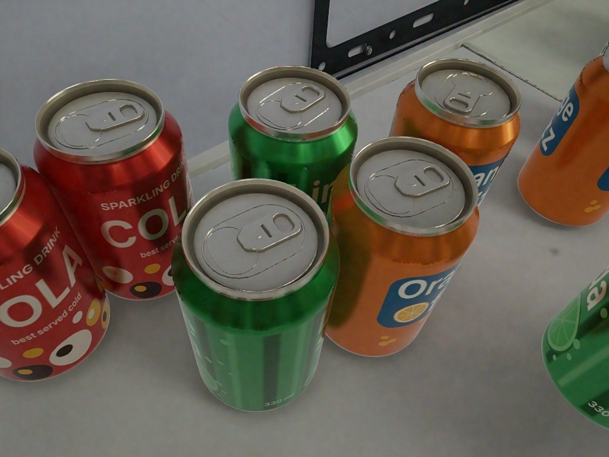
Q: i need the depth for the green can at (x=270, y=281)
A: The green can at (x=270, y=281) sits about 160 millimetres away.
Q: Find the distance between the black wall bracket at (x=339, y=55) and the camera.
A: Its depth is about 435 millimetres.
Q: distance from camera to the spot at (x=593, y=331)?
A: It's roughly 196 millimetres from the lens.
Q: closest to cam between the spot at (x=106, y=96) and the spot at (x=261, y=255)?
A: The spot at (x=261, y=255) is nearer the lens.
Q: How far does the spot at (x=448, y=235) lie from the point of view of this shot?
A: The camera is 181 millimetres from the spot at (x=448, y=235).
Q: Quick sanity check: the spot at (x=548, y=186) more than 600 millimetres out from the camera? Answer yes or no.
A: no
